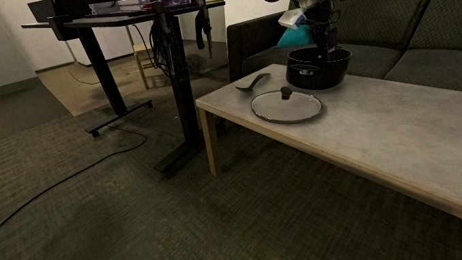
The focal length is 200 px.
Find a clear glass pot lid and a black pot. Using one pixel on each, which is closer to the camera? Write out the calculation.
Clear glass pot lid: pixel (289, 108), depth ≈ 61.2 cm
Black pot: pixel (314, 76), depth ≈ 71.5 cm
Compare the depths: 61.2 < 71.5
Answer: clear glass pot lid
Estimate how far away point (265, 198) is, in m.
0.922
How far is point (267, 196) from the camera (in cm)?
92.7
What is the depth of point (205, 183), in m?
1.032
